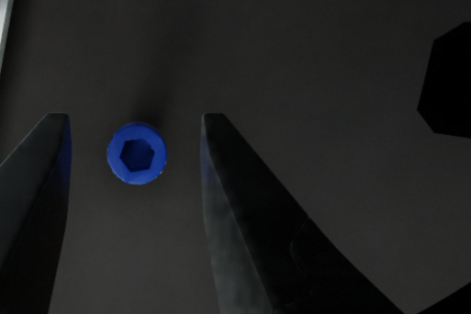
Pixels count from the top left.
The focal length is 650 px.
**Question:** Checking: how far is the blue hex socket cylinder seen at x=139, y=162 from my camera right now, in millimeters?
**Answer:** Depth: 142 millimeters.

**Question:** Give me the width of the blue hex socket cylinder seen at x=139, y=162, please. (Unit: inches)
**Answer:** roughly 0.5 inches

